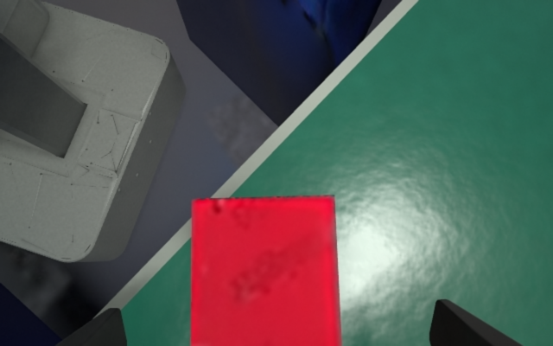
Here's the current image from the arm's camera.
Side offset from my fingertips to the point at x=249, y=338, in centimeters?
0.9 centimeters to the left.
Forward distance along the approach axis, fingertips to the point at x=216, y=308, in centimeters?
2.6 centimeters.
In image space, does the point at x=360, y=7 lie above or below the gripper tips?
Above.
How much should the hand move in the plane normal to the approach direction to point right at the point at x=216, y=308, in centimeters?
2.1 centimeters to the left, 1.9 centimeters down.
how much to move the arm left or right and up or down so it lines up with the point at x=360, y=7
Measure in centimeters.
10.0 centimeters to the right, 5.9 centimeters up.
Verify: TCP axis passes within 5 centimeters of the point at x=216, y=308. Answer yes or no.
Yes.
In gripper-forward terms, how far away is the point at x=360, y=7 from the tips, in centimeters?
41.0 centimeters.
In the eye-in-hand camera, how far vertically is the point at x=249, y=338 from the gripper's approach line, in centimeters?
2.7 centimeters down.
